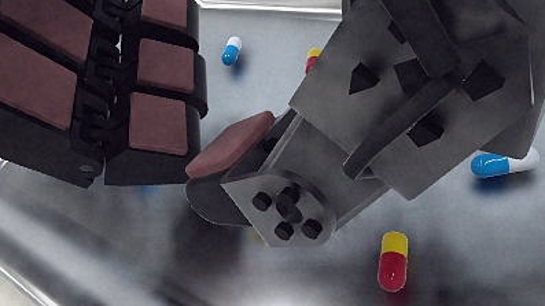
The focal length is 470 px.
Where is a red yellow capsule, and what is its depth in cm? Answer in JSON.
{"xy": [393, 250], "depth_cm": 13.4}
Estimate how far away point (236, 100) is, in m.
0.22
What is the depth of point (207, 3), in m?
0.29
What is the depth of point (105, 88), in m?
0.17
